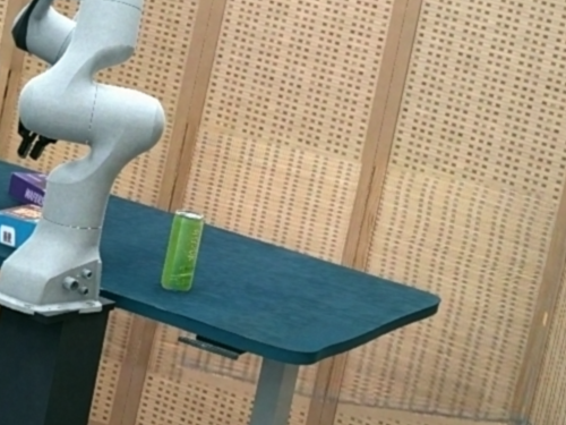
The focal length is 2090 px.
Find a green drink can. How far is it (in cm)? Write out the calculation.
Pixel: (185, 230)
Endpoints: (174, 291), (190, 211)
Span in the image = sqrt((190 - 174)**2 + (291 - 211)**2) = 82 px
True span ~ 15.4 cm
Depth = focal length * true span / span in the image = 2090 * 15.4 / 82 = 392.5 cm
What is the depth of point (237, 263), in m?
4.24
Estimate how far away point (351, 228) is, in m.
4.71
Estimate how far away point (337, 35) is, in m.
4.71
